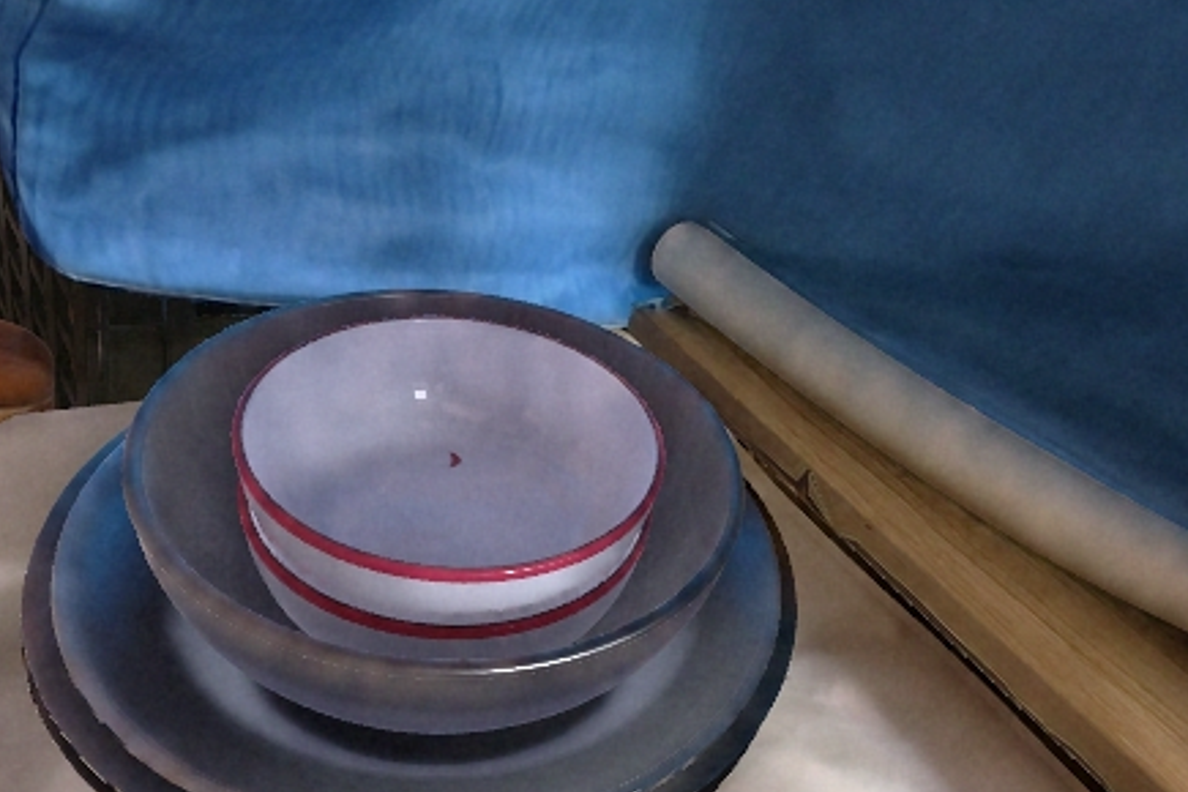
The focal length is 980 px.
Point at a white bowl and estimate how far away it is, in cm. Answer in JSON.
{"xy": [531, 465], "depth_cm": 24.4}
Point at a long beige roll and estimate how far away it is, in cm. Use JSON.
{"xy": [932, 438], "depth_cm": 24.1}
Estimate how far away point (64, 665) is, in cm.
18.1
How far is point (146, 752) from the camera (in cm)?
16.8
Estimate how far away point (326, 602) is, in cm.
18.3
